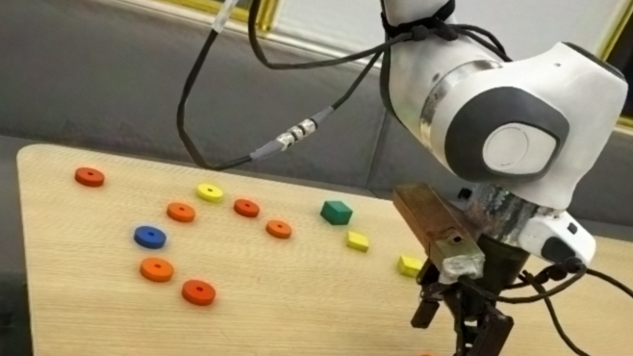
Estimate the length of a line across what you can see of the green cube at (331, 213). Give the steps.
True size ≈ 4.8 cm
Edges: (320, 213), (351, 213)
Size in pixels = 351 - 320 = 31 px
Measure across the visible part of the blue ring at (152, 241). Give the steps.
True size ≈ 3.6 cm
Edges: (134, 233), (165, 241)
Size in pixels = √((165 - 134)² + (241 - 233)²) = 32 px
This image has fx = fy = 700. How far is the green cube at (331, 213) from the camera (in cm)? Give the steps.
Distance = focal length · true size / size in pixels = 700 · 4.8 / 31 = 108.4 cm
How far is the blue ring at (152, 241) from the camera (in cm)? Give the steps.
Distance = focal length · true size / size in pixels = 700 · 3.6 / 32 = 78.8 cm
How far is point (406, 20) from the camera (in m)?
0.62
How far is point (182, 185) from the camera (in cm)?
99.3
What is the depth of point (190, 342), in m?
0.69
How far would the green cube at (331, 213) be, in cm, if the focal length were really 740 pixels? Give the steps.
Distance = focal length · true size / size in pixels = 740 · 4.8 / 31 = 114.6 cm
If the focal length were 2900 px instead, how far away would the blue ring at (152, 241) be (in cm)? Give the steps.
Distance = focal length · true size / size in pixels = 2900 · 3.6 / 32 = 326.2 cm
